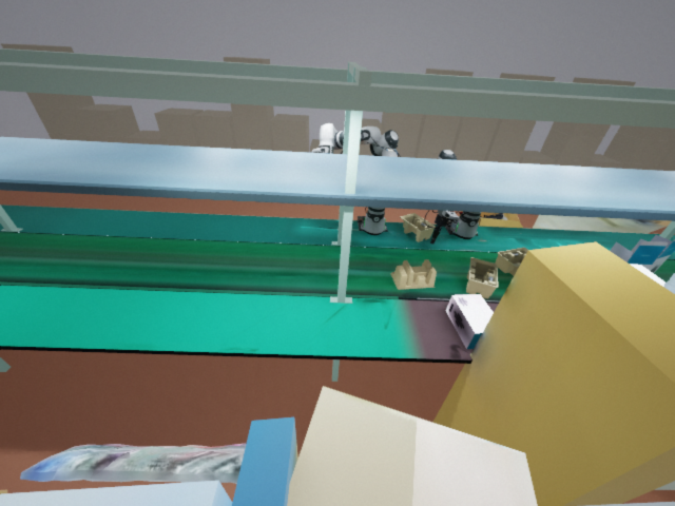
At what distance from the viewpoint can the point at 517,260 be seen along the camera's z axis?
1.722m

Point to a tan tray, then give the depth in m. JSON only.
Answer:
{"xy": [479, 273], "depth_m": 1.640}

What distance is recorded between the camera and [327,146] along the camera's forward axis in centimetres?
158.8

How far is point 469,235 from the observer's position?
1.941 m

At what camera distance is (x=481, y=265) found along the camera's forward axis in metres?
1.613

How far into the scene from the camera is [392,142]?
181.4 cm

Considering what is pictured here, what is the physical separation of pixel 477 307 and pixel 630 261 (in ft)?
2.963

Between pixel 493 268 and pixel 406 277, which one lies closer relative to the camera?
pixel 406 277

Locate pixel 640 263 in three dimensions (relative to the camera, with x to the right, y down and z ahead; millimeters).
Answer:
(1568, 52, 1429)

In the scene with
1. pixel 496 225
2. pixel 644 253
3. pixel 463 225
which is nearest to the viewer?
pixel 644 253

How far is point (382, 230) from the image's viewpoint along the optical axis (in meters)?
1.946

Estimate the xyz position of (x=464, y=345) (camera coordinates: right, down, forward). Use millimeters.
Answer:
(563, 409, 1225)

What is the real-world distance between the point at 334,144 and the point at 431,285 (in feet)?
3.251

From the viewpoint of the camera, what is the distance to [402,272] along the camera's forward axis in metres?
1.492

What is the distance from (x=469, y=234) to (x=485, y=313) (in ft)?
2.779

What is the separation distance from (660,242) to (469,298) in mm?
1007

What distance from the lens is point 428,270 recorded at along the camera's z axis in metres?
1.550

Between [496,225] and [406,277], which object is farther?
[496,225]
